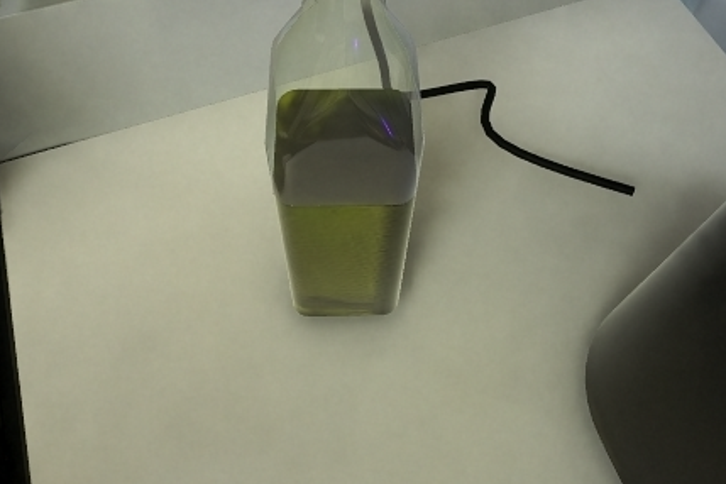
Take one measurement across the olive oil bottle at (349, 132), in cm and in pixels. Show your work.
Physical span ≈ 5.4 cm
Opposite edges: (266, 132), (422, 132)
Span in pixels = 422 − 266 = 156 px
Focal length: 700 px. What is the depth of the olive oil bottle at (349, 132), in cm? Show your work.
Depth = focal length × physical span ÷ span in pixels = 700 × 5.4 ÷ 156 = 24.2 cm
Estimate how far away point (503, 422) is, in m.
0.353
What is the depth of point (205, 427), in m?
0.348
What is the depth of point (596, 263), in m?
0.402
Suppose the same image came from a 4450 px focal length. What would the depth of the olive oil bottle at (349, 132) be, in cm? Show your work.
Depth = focal length × physical span ÷ span in pixels = 4450 × 5.4 ÷ 156 = 154.0 cm
